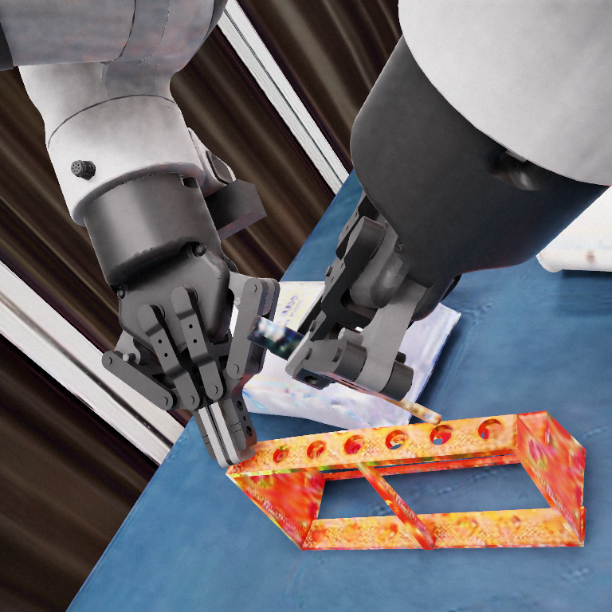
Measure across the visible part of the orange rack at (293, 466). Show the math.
Actual span ≈ 20.1 cm
Edges: (236, 485), (584, 478)
Span in the image = sqrt((584 - 236)^2 + (485 - 478)^2) = 348 px
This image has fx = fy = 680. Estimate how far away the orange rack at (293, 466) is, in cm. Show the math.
Depth = focal length * actual span / span in the image = 680 * 20.1 / 348 = 39.3 cm
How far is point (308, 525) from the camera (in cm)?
46.4
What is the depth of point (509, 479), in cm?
40.7
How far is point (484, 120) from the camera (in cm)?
16.2
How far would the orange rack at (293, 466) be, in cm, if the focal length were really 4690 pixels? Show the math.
Depth = focal length * actual span / span in the image = 4690 * 20.1 / 348 = 270.9 cm
